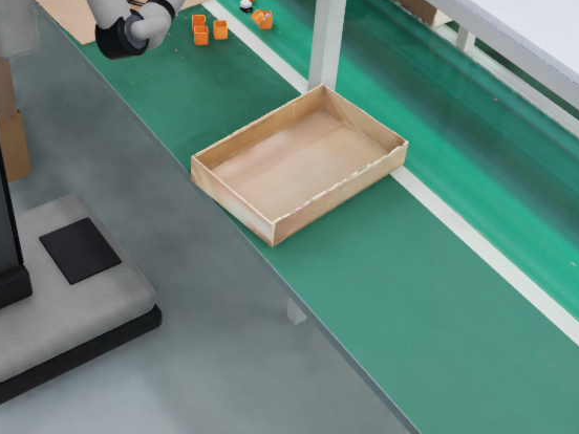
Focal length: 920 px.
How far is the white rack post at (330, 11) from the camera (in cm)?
193.5
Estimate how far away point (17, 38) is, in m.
1.871
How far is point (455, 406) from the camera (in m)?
1.514
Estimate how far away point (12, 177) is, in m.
2.934
